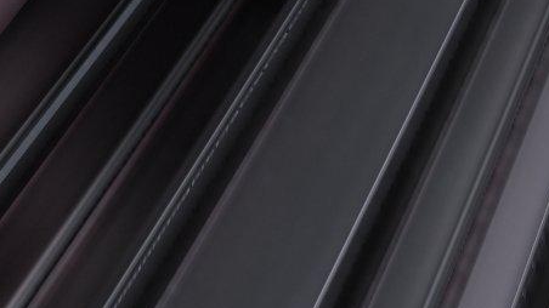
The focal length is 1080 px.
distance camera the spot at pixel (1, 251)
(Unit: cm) Approx. 23.5 centimetres
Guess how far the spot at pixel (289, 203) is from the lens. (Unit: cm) Approx. 25.6 centimetres
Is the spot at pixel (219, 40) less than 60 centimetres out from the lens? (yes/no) Yes
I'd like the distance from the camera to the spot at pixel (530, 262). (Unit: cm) Approx. 25.9 centimetres
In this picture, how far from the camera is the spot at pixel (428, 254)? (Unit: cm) Approx. 25.5 centimetres
